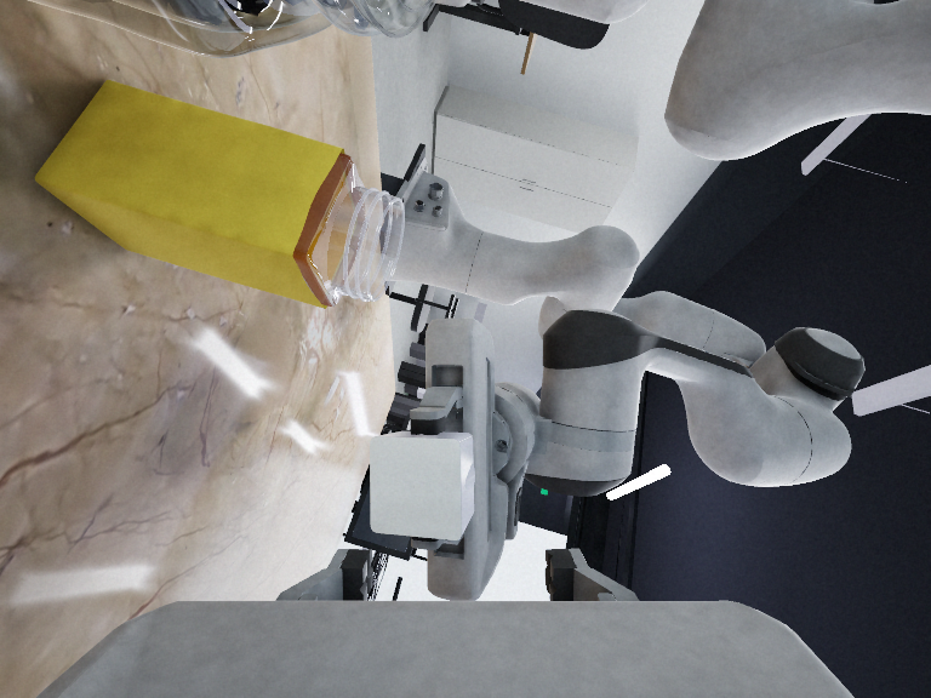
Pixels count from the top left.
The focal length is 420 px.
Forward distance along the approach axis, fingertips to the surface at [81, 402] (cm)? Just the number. 2.9
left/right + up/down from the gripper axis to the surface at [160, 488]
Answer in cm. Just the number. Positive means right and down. (-20.9, 1.1)
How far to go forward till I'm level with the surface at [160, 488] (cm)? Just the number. 10.6
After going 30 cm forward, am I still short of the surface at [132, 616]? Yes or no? No.
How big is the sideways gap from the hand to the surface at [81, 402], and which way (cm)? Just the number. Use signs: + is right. -18.9
